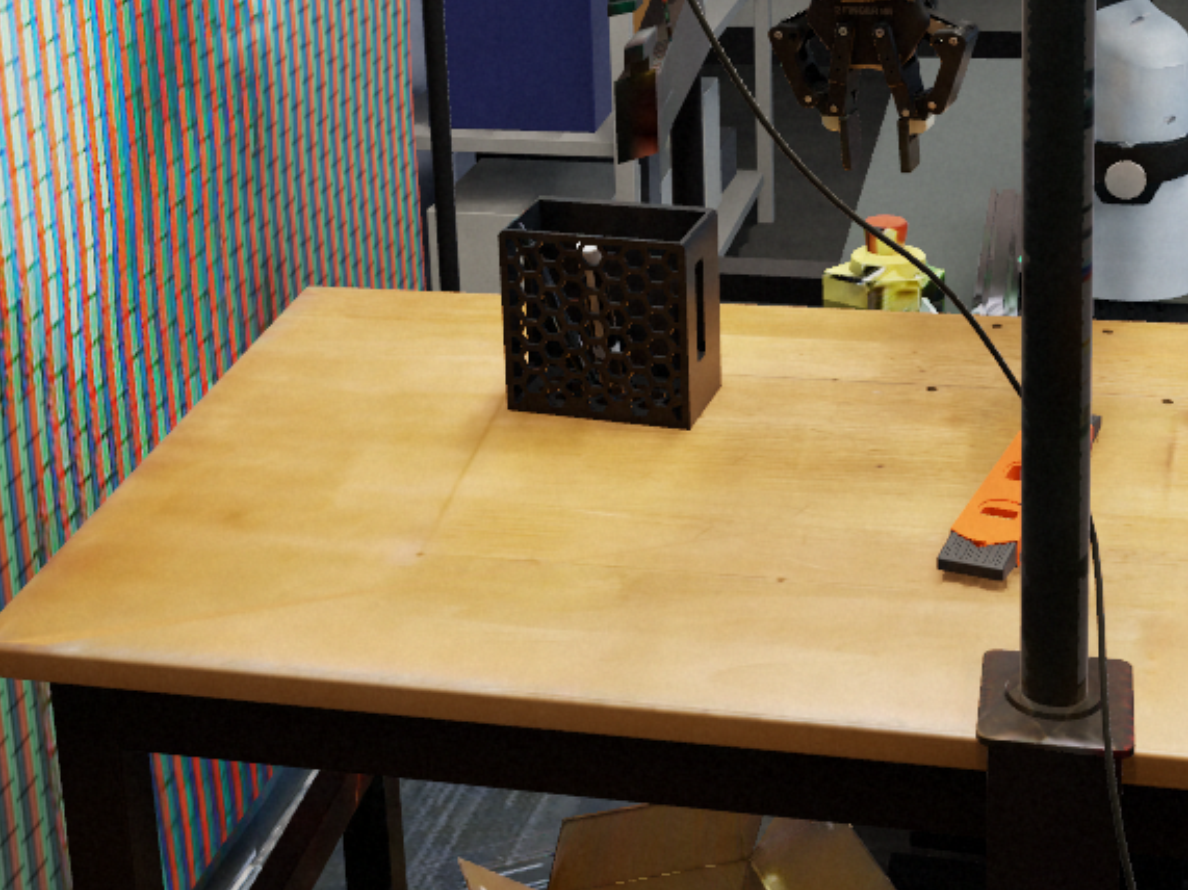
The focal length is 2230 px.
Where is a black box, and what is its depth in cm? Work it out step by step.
Location: (677, 308)
Endpoints: (609, 199), (609, 422)
Apparent span = 422 - 199 = 223 px
Actual span ≈ 15.6 cm
Depth = focal length × actual span / apparent span = 2230 × 15.6 / 223 = 156.0 cm
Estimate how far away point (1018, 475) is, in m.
1.406
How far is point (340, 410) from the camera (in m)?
1.587
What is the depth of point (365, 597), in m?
1.317
